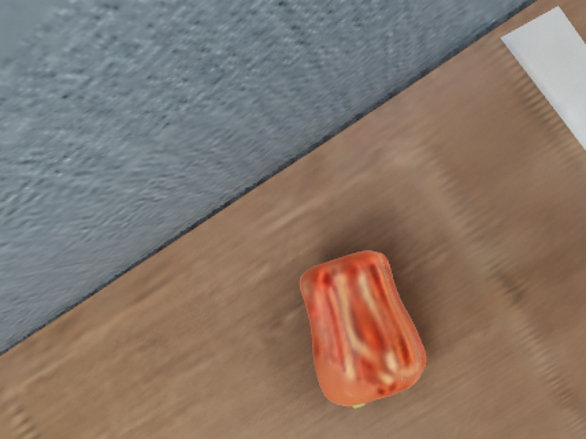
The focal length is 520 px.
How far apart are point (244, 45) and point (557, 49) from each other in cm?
14.0

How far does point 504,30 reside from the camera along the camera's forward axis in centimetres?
21.4

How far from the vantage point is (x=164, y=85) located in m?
0.139

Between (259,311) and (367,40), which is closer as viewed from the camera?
(367,40)

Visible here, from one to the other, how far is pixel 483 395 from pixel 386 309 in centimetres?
6.9

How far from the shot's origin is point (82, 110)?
13.2 cm

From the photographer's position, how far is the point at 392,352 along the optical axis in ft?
0.597

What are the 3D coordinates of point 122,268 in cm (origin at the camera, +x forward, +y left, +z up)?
(25.6, 7.0, -2.4)

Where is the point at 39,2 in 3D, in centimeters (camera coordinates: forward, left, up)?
(10.0, 3.6, 3.2)

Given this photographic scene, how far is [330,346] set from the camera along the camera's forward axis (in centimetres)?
19.1

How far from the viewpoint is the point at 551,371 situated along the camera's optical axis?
7.93 inches

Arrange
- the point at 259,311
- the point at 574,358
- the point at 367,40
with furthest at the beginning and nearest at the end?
the point at 259,311
the point at 574,358
the point at 367,40

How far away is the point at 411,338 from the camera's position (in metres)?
0.186

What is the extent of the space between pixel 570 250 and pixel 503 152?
0.051 meters

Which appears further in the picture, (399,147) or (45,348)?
(45,348)

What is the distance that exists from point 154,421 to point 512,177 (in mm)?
193

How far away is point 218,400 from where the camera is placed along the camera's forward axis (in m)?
0.241
